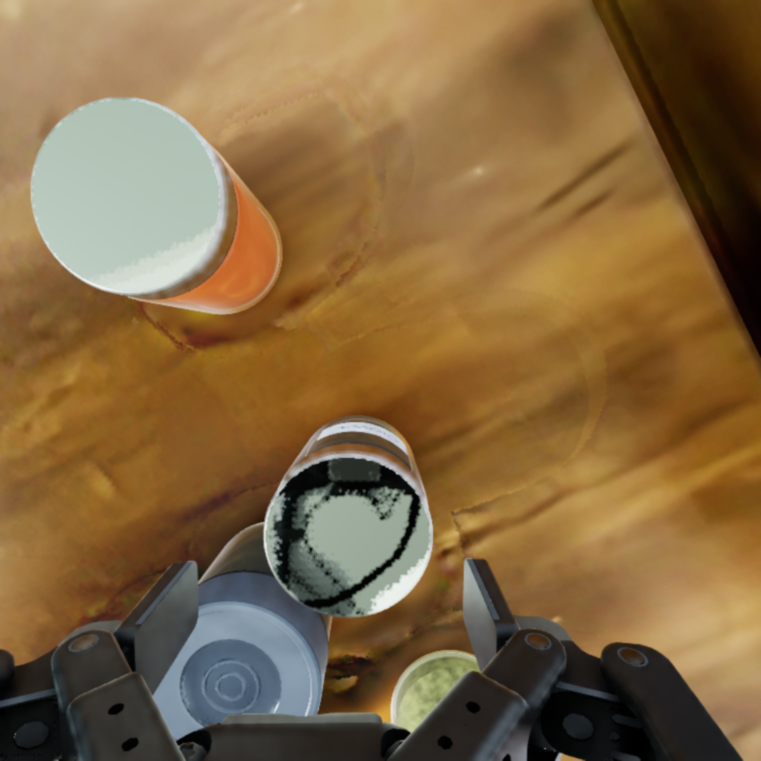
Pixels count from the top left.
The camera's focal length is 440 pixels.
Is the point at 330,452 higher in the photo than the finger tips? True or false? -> true
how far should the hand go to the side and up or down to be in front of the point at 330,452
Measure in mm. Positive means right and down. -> (-4, -34)
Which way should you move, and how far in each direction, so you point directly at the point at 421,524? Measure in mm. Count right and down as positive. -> (34, -5)
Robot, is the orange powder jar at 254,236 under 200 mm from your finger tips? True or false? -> true
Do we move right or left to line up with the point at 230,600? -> left
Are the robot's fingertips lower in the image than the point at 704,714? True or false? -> false
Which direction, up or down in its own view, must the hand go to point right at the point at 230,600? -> down
